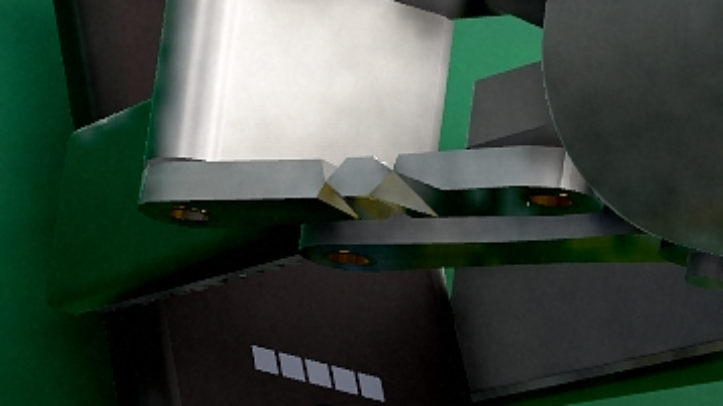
How far into the scene is the spot at pixel x=243, y=336, counting from the camera? -> approximately 22.9 inches
How far into the scene is the spot at pixel x=691, y=55, counting from the camera? -> approximately 17.7 inches
I'd like the distance from the camera to the spot at pixel x=463, y=312. -> approximately 23.8 inches
I want to know how far the spot at pixel x=217, y=231 is from the camera. -> approximately 21.2 inches
Between the spot at pixel x=463, y=312 and the spot at pixel x=691, y=55, how far is it? -> approximately 6.2 inches
